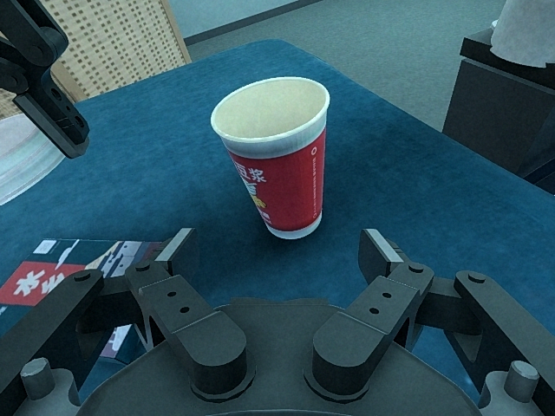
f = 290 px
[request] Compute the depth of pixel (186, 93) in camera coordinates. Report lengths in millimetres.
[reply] Roughly 511 mm.
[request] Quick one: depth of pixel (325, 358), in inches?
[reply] Pixel (325, 358) sits about 2.3 in away.
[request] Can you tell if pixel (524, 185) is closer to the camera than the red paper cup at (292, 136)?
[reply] no
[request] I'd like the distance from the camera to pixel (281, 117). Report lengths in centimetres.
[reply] Roughly 23.2 cm.
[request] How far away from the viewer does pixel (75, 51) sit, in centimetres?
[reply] Pixel (75, 51) sits about 73.1 cm away.
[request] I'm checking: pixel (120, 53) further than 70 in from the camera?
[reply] no
